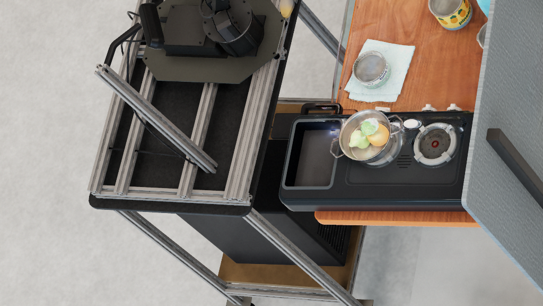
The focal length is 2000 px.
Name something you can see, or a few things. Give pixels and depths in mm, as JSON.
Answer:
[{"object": "toy", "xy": [375, 133], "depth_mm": 3540}, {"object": "folded cloth", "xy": [402, 62], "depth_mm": 3676}, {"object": "small can", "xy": [374, 70], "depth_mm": 3668}, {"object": "silver pot", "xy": [358, 117], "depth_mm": 3585}]

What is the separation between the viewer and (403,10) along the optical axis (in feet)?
12.230

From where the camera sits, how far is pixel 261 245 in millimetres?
4131

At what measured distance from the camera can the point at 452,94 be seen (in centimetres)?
360.8

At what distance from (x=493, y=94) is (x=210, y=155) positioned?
720mm

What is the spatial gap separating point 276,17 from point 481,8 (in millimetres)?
446

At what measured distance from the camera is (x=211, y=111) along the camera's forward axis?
3.804m

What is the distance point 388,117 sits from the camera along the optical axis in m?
3.552

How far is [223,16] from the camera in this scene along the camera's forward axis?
368.3cm

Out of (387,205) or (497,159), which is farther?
(387,205)

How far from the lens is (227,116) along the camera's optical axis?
3.811 m

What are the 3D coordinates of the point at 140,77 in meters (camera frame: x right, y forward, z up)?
(-0.259, 3.940, 0.149)

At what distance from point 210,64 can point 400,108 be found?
39.5 centimetres

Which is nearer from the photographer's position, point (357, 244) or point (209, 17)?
point (209, 17)

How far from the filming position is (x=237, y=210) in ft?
12.182

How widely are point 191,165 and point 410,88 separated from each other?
44.0cm

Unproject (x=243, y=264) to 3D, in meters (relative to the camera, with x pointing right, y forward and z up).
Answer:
(-0.061, 4.275, -0.238)

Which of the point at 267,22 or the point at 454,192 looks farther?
the point at 267,22
